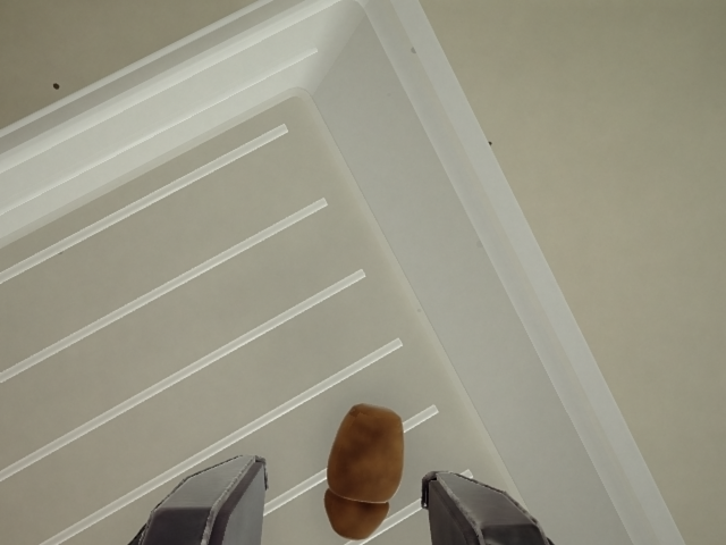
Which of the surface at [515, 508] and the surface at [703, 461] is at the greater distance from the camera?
The more distant is the surface at [703, 461].

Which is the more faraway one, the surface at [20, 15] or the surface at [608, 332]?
The farther one is the surface at [608, 332].

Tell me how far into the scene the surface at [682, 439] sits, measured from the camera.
Looks like 13.5 centimeters.

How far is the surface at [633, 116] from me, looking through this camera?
I'd estimate 12.9 centimeters.

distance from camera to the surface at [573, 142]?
I'd estimate 12.7 centimeters.

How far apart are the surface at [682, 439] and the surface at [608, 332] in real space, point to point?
roughly 2.5 centimeters

